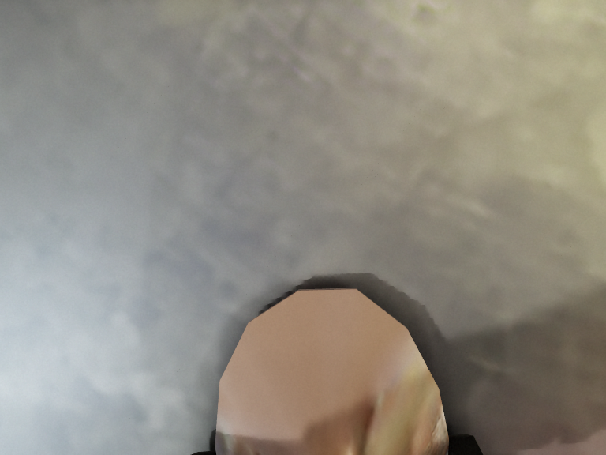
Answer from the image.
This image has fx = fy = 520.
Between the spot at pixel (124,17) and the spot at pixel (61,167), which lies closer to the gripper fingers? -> the spot at pixel (61,167)
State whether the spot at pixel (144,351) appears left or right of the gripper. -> left
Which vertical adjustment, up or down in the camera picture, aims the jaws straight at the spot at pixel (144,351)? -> up
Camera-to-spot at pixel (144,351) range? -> 165 millimetres
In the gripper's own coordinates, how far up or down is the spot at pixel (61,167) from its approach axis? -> up by 91 millimetres
